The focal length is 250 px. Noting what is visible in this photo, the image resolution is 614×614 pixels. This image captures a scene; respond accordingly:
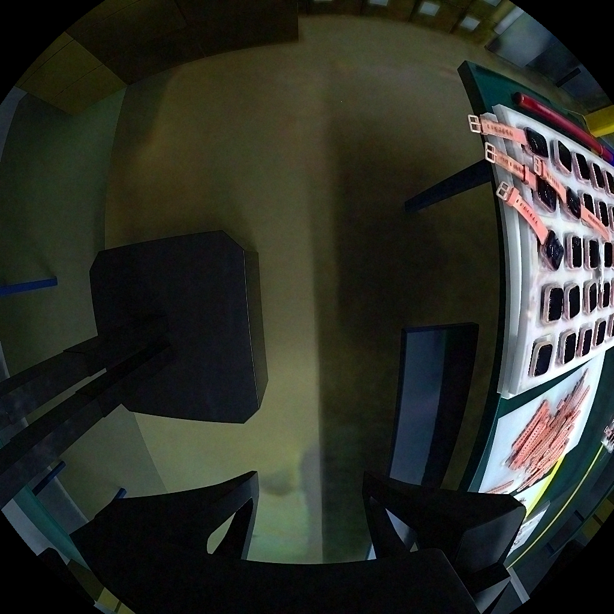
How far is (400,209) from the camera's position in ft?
2.838

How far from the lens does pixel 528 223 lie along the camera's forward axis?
0.615ft

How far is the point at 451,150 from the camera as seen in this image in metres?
0.813

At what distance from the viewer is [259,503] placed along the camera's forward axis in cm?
112.9

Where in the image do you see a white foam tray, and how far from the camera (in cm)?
(514, 307), 22.3 cm

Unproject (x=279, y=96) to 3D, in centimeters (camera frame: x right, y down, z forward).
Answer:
(-11.3, -85.3, 77.5)

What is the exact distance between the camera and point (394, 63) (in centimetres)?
73.0

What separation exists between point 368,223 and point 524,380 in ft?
2.518

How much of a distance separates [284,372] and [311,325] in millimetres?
218

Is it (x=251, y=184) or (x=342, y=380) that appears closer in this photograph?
(x=251, y=184)

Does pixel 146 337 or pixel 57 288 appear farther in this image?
pixel 57 288

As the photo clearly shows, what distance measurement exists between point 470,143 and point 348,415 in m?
1.344

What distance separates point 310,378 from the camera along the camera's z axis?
0.979m

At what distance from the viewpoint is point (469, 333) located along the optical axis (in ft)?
1.305

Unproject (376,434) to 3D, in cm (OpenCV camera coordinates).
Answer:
(31.9, 58.7, 103.6)

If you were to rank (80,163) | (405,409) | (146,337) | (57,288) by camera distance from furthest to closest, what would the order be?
(57,288)
(80,163)
(146,337)
(405,409)

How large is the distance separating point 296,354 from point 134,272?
2.138 ft

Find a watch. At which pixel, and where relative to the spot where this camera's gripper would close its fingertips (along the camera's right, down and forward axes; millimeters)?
[511,196], offset (206, -194, 84)

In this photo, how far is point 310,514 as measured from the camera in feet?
3.766
